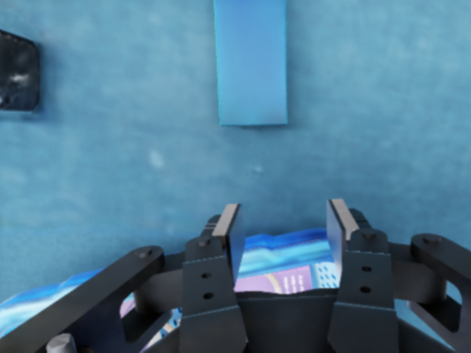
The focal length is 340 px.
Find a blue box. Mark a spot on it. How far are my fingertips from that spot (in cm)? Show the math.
Where the fingertips would meet: at (285, 225), depth: about 15.6 cm
Blue box: at (259, 70), depth: about 25.6 cm
Ahead = object depth - fingertip depth = 25.6 - 15.6 = 10.0 cm
Right of the fingertips: about -1.6 cm
Down from the fingertips: about -10.3 cm
Straight-line distance = sqrt(ahead^2 + right^2 + down^2) = sqrt(10.0^2 + (-1.6)^2 + (-10.3)^2) = 14.4 cm
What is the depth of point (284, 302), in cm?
8.4
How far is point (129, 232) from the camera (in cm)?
31.3
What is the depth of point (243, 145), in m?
0.303
